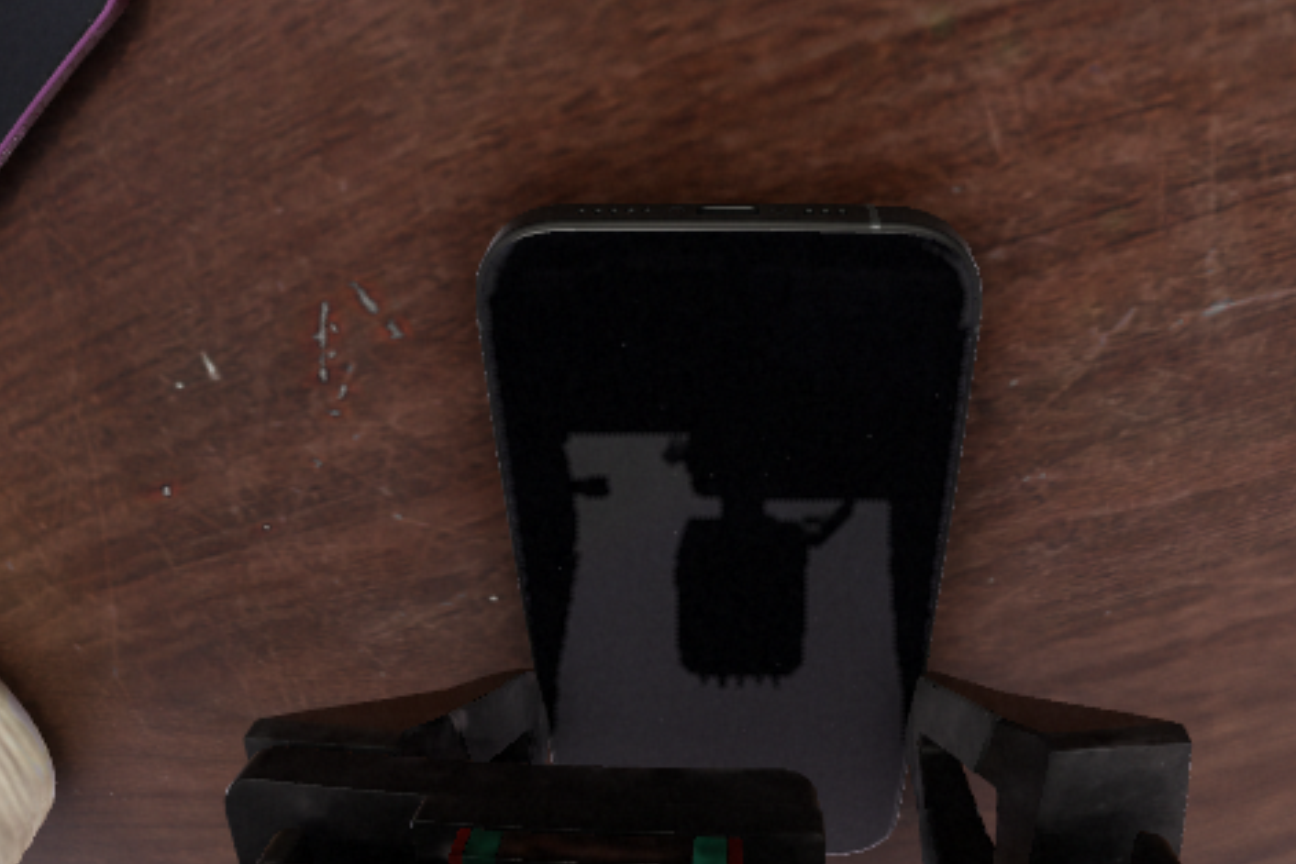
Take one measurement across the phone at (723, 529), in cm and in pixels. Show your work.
Actual size ≈ 7.0 cm
Endpoints: (509, 529), (948, 529)
Apparent size = 948 - 509 = 439 px
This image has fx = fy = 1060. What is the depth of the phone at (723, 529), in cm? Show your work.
Depth = focal length × actual size / apparent size = 1060 × 7.0 / 439 = 16.9 cm
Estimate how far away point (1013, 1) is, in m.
0.130
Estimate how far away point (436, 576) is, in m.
0.193
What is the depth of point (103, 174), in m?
0.146
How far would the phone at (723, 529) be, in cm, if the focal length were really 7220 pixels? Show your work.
Depth = focal length × actual size / apparent size = 7220 × 7.0 / 439 = 115.1 cm
